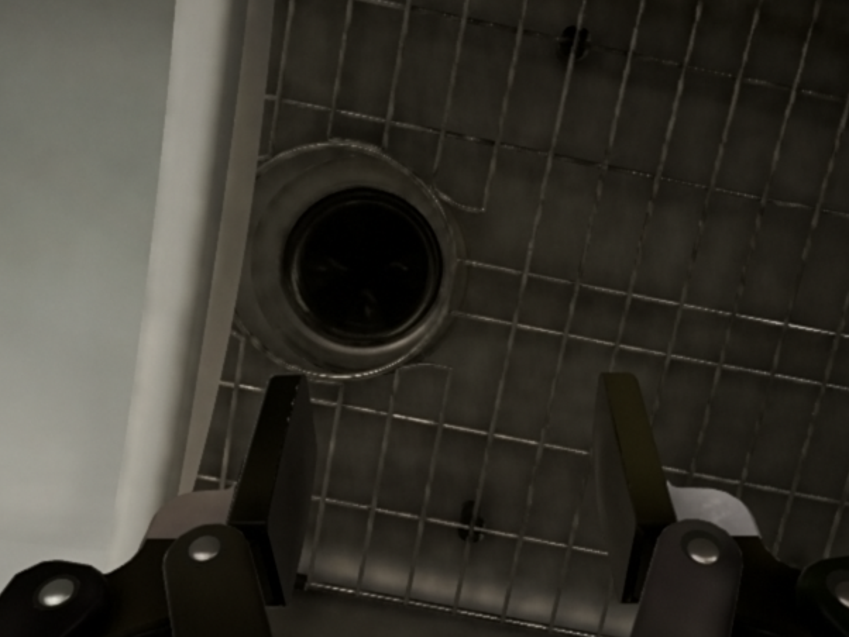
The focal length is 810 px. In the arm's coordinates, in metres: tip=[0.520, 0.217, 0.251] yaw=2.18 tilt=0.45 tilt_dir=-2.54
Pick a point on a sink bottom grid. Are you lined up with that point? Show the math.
Sink bottom grid: at (573, 42)
Spot straight below the gripper: (455, 262)
Error right in the picture ≈ 0.055 m
Error up in the picture ≈ 0.104 m
Picture right, in the arm's axes = (cos(yaw), sin(yaw)) = (cos(2.18), sin(2.18)) = (-0.572, 0.820)
Picture up, in the arm's axes = (-sin(yaw), cos(yaw)) = (-0.820, -0.572)
Move = error right * picture right + error up * picture up = 0.055 * (-0.572, 0.820) + 0.104 * (-0.820, -0.572) = (-0.117, -0.014) m
New position = tip + move = (0.520, 0.217) + (-0.117, -0.014) = (0.403, 0.203) m
Distance to move = sqrt((-0.117)^2 + (-0.014)^2) = 0.118 m
Lined up (within 0.02 m)? 0.118 >= 0.02, so no
